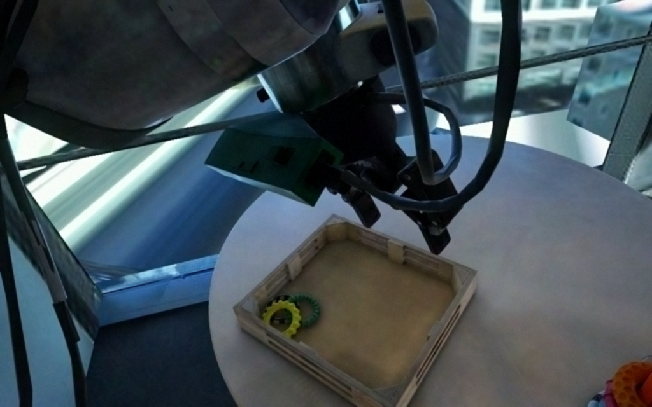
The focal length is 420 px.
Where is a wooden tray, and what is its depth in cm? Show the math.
Position in the image: (370, 299)
Edges: (284, 259), (439, 351)
Apparent span = sqrt((439 - 284)^2 + (351 - 259)^2) = 180 px
True span: about 30.5 cm
Distance = focal length * true span / apparent span = 420 * 30.5 / 180 = 71.2 cm
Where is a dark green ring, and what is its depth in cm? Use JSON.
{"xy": [314, 303], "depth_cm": 72.9}
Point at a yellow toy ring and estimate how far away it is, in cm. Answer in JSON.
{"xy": [290, 331], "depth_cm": 68.1}
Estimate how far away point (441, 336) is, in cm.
63.0
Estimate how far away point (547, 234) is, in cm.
81.9
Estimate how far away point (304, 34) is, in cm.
18.8
